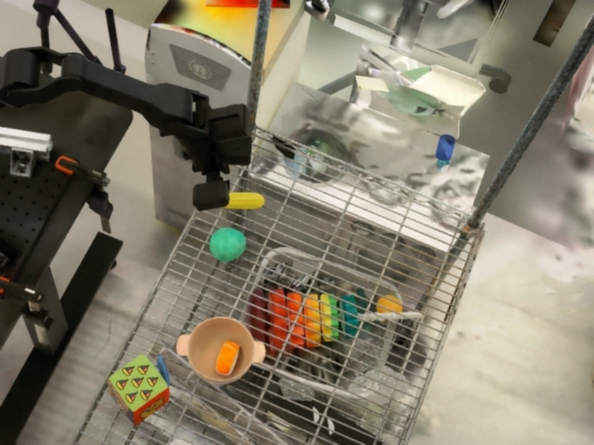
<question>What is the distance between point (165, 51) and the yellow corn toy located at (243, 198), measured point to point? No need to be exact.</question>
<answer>Between point (165, 51) and the yellow corn toy located at (243, 198), the distance is 1 foot.</answer>
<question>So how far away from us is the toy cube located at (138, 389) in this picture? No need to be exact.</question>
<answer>The toy cube located at (138, 389) is at a depth of 6 feet.</answer>
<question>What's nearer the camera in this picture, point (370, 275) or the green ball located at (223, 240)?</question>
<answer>In this photo, of point (370, 275) and the green ball located at (223, 240), the one closer to the camera is the green ball located at (223, 240).</answer>
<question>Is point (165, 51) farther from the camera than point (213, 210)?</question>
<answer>Nope</answer>
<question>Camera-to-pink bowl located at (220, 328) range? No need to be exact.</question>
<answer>The camera sees the pink bowl located at (220, 328) at a depth of 6 feet.</answer>
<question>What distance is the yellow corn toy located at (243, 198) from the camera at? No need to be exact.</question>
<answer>The camera is separated from the yellow corn toy located at (243, 198) by 6 feet.</answer>
